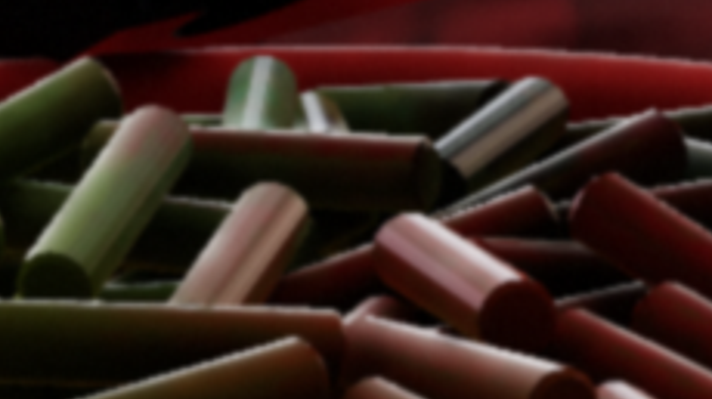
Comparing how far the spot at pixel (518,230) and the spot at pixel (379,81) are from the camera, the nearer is the spot at pixel (518,230).
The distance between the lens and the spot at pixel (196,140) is 60.5 cm.
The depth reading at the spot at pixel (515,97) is 63.2 cm.
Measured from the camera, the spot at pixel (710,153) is 62.7 cm away.
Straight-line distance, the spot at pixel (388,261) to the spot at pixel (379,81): 11.7 cm.
